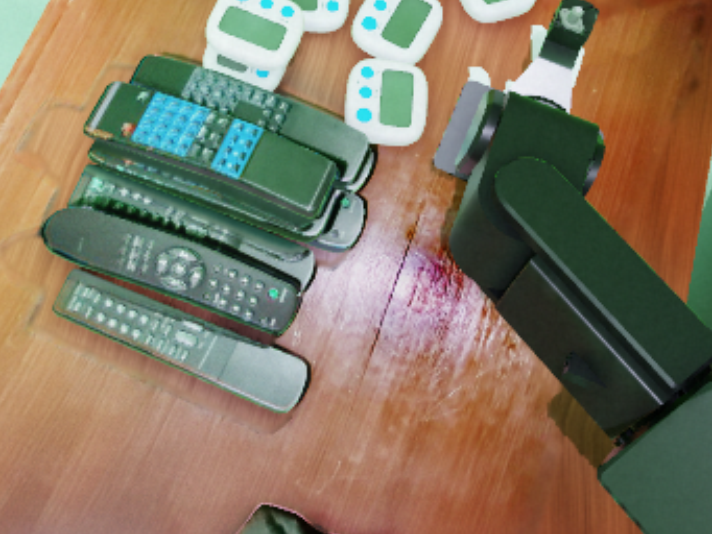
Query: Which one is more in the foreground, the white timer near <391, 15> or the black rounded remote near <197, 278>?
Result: That's the black rounded remote.
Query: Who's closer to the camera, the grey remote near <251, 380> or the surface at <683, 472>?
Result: The surface at <683, 472> sits closer.
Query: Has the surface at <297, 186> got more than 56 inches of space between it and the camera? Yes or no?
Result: no
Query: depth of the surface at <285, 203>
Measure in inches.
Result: Roughly 28.1 inches from the viewpoint.
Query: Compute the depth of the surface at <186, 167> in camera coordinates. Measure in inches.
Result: Somewhere near 28.6 inches.
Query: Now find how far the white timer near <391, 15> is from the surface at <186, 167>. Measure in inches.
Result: About 9.2 inches, straight-line.
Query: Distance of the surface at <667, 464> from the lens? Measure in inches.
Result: 19.1 inches.
